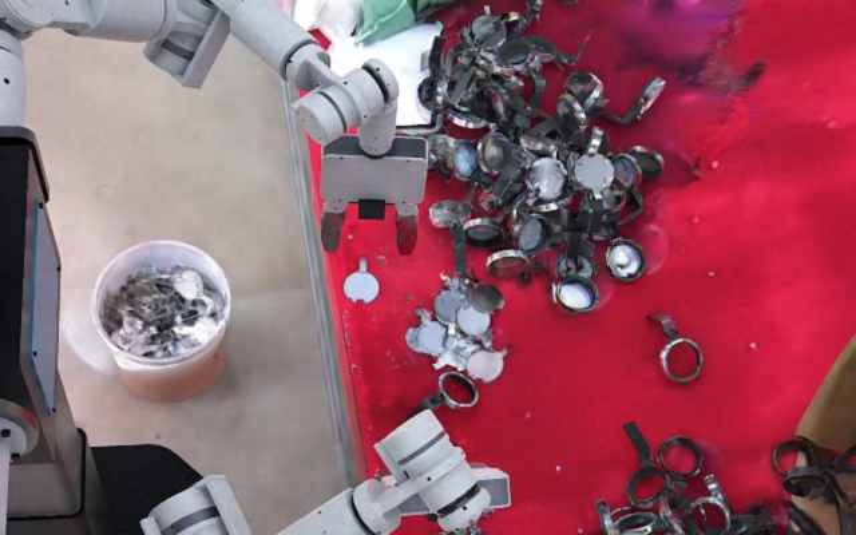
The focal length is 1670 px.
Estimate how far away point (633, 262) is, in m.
2.718
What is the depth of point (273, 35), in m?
2.290
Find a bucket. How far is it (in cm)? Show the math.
Position in the image: (166, 379)
Opposite edges: (160, 240), (160, 402)
Apparent size = 402 - 240 = 162 px
Actual size ≈ 32.6 cm
Distance from the camera = focal length · actual size / apparent size = 1670 · 32.6 / 162 = 336.1 cm
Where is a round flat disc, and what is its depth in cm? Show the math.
Position in the image: (361, 281)
Opposite edges: (343, 289), (374, 274)
Apparent size = √((374 - 343)² + (289 - 274)²) = 34 px
Actual size ≈ 5.5 cm
Distance from the camera = focal length · actual size / apparent size = 1670 · 5.5 / 34 = 270.1 cm
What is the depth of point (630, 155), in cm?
275.9
